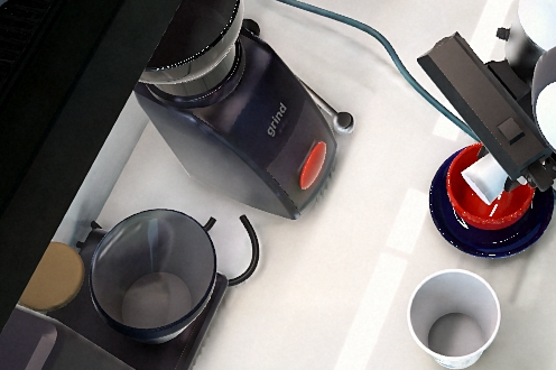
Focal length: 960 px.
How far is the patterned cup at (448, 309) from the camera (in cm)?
90.8
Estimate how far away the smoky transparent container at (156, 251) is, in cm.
93.2
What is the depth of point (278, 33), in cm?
116.7
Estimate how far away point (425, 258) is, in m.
1.04
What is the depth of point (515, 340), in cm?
100.3
